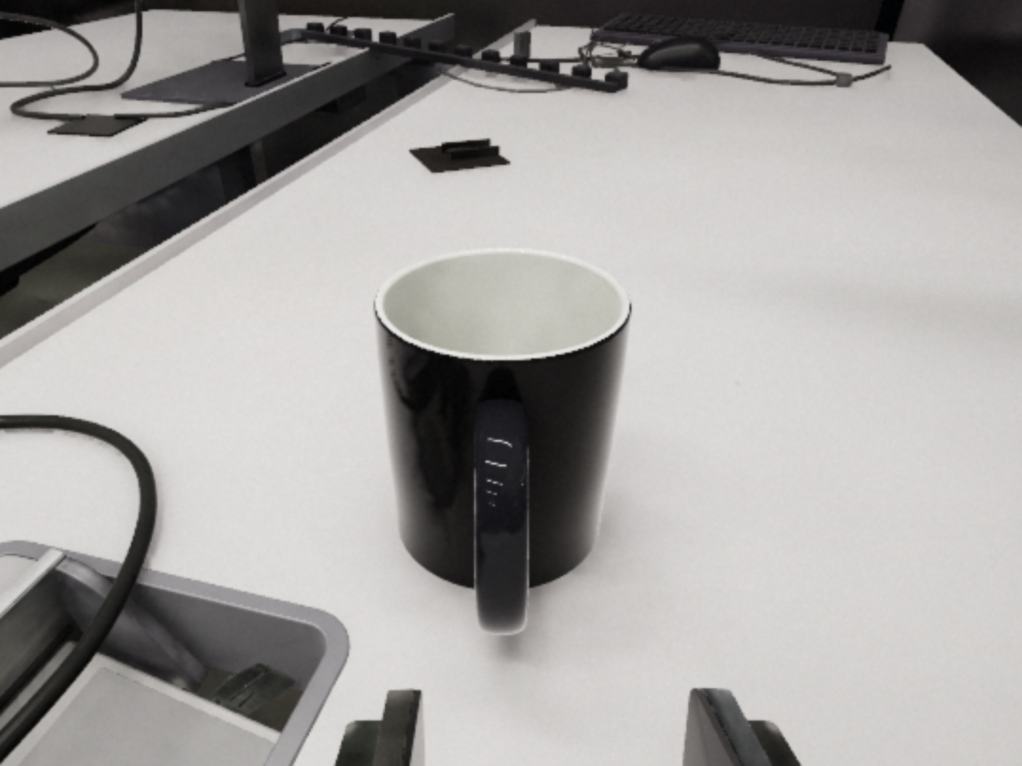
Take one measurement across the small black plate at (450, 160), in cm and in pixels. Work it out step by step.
True size ≈ 8.0 cm
Edges: (417, 160), (500, 150)
Size in pixels = √((500 − 417)² + (160 − 150)²) = 84 px
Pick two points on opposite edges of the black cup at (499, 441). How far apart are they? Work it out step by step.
True size ≈ 7.7 cm
Edges: (387, 441), (614, 441)
Size in pixels = 614 − 387 = 227 px
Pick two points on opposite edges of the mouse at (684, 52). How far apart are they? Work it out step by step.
True size ≈ 10.5 cm
Edges: (641, 54), (718, 52)
Size in pixels = √((718 − 641)² + (54 − 52)²) = 77 px
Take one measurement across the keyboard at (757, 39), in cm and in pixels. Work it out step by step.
True size ≈ 44.6 cm
Edges: (601, 27), (887, 49)
Size in pixels = √((887 − 601)² + (49 − 27)²) = 287 px
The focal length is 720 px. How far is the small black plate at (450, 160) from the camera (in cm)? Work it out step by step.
Distance = focal length × true size / size in pixels = 720 × 8.0 / 84 = 68.6 cm
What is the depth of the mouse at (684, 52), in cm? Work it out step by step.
Distance = focal length × true size / size in pixels = 720 × 10.5 / 77 = 98.2 cm
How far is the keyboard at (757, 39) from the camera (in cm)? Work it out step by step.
Distance = focal length × true size / size in pixels = 720 × 44.6 / 287 = 111.9 cm
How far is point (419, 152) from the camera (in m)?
0.69
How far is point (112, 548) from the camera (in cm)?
27.7
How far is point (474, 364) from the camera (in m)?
0.20
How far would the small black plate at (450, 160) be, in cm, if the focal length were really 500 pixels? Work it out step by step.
Distance = focal length × true size / size in pixels = 500 × 8.0 / 84 = 47.6 cm
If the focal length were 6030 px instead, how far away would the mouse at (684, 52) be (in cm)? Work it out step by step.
Distance = focal length × true size / size in pixels = 6030 × 10.5 / 77 = 822.3 cm
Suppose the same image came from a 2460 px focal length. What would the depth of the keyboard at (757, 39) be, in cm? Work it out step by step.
Distance = focal length × true size / size in pixels = 2460 × 44.6 / 287 = 382.3 cm
